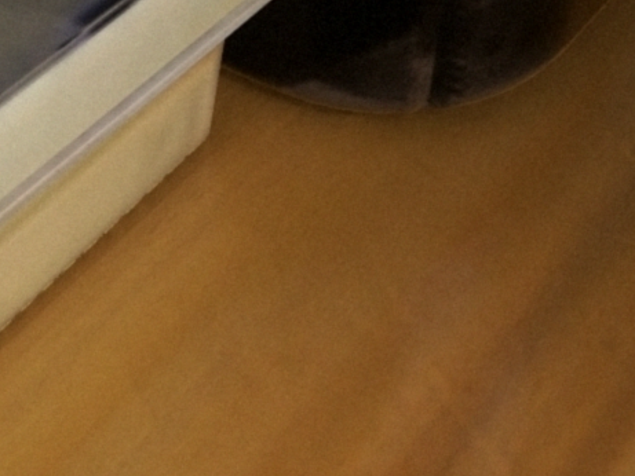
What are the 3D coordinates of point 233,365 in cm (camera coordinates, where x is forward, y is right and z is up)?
(24.6, -1.5, -2.2)

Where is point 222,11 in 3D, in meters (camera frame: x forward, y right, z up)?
(0.251, -0.017, 0.040)

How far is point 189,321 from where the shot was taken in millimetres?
253

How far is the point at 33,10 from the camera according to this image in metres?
0.220

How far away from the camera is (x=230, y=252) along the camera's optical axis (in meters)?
0.265

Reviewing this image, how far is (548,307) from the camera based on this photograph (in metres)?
0.259

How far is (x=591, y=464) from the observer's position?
0.769ft

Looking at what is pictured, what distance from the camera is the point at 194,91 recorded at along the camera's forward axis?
0.889 feet

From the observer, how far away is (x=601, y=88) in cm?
30.5

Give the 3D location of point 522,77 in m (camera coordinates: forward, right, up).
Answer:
(0.291, 0.041, 0.032)

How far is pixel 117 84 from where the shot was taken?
231 mm

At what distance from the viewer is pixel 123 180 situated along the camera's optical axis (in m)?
0.262
